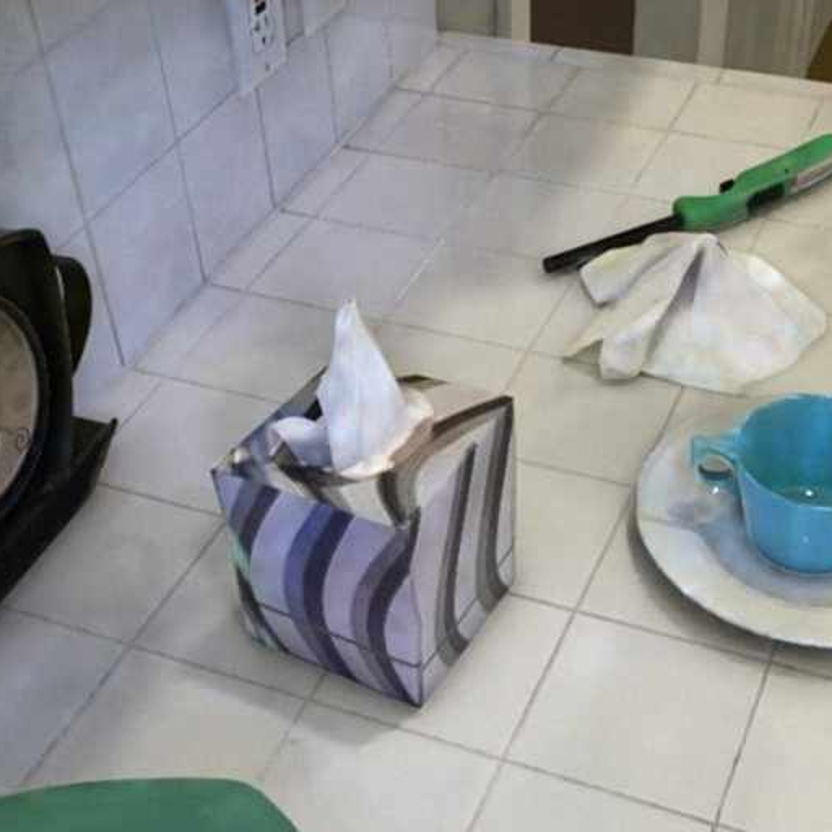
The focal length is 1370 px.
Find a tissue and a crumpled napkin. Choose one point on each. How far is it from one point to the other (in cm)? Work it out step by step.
Tissue: pixel (358, 384), depth ≈ 67.1 cm
Crumpled napkin: pixel (706, 286), depth ≈ 95.8 cm
Offset across the image ≈ 24.7 cm
Depth offset = 95.8 − 67.1 = 28.7 cm
Distance = √(offset across the image² + depth offset²) = √(24.7² + 28.7²) = 37.9 cm
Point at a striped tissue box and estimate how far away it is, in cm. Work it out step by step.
Pixel: (441, 550)
Edge pixels: (227, 537), (514, 537)
Apparent size = 514 − 227 = 287 px
Actual size ≈ 15.6 cm
Depth = focal length × actual size / apparent size = 1370 × 15.6 / 287 = 74.5 cm
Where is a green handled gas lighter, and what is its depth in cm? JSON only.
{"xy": [736, 194], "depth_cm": 104.5}
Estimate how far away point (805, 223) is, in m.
1.054
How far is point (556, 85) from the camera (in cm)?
123.2
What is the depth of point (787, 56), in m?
2.589
